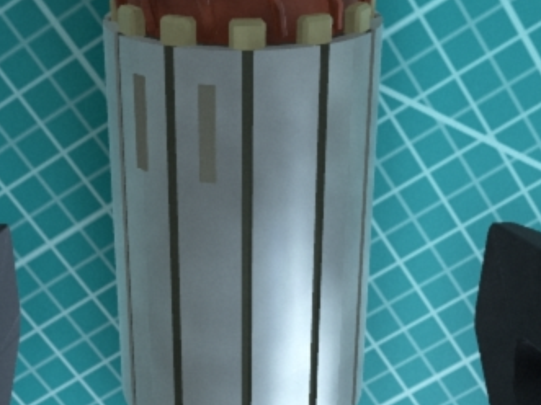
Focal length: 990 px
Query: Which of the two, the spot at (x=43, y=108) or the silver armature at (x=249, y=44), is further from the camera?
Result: The spot at (x=43, y=108)
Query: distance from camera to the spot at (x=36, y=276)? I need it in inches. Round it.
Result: 6 inches
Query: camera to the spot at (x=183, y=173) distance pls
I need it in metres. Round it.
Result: 0.10 metres
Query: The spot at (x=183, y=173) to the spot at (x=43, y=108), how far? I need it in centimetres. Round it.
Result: 4 centimetres
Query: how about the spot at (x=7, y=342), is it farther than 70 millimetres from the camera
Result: Yes
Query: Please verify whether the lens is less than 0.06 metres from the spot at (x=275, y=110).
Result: No
